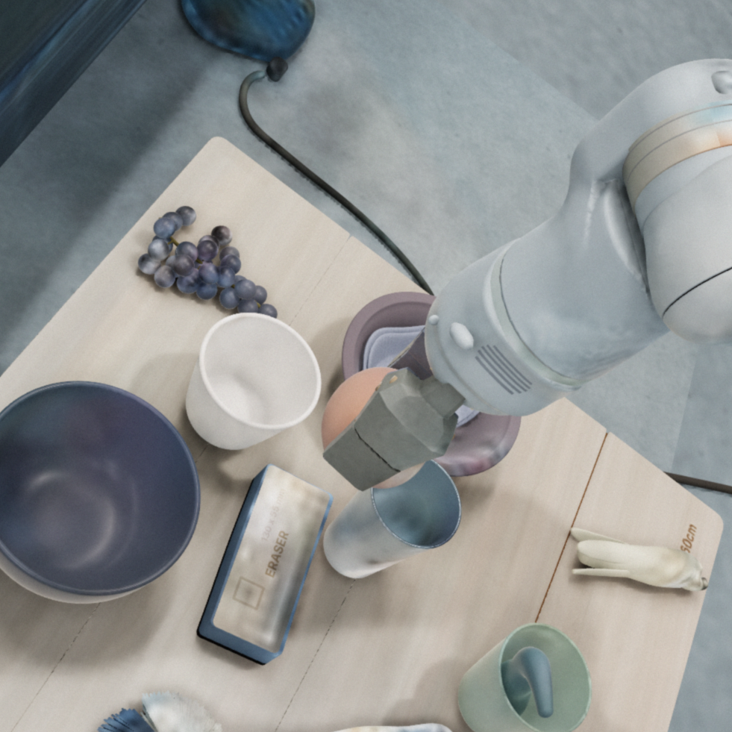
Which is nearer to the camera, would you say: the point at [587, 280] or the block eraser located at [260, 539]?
point at [587, 280]

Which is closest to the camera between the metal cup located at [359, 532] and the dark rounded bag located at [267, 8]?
metal cup

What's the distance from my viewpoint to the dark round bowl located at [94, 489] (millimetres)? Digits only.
792

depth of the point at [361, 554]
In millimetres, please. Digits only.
814

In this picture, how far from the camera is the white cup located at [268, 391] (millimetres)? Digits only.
886

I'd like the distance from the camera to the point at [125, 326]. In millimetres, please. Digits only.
871

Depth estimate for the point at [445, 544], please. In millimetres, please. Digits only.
914

